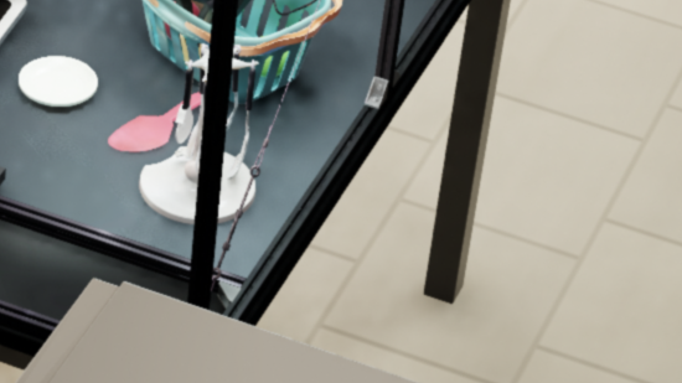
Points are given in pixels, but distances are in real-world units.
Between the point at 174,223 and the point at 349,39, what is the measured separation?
45.3 cm

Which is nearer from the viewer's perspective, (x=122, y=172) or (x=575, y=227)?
(x=122, y=172)

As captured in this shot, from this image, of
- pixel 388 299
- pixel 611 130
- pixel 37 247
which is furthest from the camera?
pixel 611 130

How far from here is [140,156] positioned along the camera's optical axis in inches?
146.21

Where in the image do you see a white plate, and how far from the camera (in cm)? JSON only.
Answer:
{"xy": [77, 84], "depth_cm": 380.9}

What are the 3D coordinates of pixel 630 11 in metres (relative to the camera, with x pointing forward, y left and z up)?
(5.390, -0.513, 0.318)

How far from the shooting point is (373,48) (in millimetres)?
3935

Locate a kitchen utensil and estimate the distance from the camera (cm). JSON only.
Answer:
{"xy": [180, 135], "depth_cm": 360.6}

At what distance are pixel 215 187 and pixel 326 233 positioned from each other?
5.311 ft

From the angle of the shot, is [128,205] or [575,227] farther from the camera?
[575,227]

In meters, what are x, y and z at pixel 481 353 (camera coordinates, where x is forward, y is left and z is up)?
(4.643, -0.215, -0.248)

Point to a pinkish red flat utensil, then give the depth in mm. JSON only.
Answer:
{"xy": [139, 127], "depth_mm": 3755}

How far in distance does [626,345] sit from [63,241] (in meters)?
1.365

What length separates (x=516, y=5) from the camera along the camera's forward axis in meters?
5.370

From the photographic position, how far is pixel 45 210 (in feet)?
11.867

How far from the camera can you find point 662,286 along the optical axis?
481.0 centimetres

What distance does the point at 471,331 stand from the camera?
4681 millimetres

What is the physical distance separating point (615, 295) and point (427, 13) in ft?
3.124

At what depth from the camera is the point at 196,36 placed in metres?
3.741

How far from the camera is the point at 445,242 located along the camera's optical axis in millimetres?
4657
